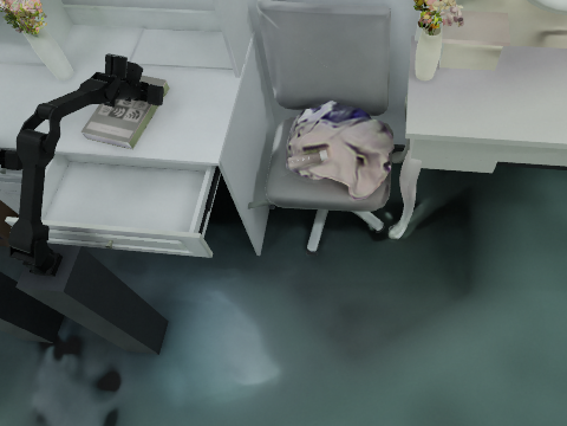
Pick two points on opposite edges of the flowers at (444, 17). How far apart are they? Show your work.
Actual span: about 12.7 cm
Opposite edges: (420, 17), (463, 17)
Span in the image = 463 - 420 = 43 px
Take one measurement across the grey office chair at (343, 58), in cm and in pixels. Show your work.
Actual span: about 46.2 cm
Opposite edges: (266, 55), (389, 61)
Span in the image = sqrt((389 - 266)^2 + (61 - 55)^2) = 123 px
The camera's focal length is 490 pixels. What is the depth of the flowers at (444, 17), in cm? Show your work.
Distance from the camera = focal length * actual span / span in the image = 490 * 12.7 / 43 = 144.7 cm
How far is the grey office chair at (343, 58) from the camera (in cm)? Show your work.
Distance from the camera = focal length * actual span / span in the image = 490 * 46.2 / 123 = 184.0 cm
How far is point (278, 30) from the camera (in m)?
1.728
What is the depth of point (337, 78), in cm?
186.7
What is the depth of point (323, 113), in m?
1.908
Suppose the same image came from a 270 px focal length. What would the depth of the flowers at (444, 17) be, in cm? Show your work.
Distance from the camera = focal length * actual span / span in the image = 270 * 12.7 / 43 = 79.7 cm
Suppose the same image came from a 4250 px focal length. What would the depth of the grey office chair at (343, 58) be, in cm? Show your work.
Distance from the camera = focal length * actual span / span in the image = 4250 * 46.2 / 123 = 1596.3 cm
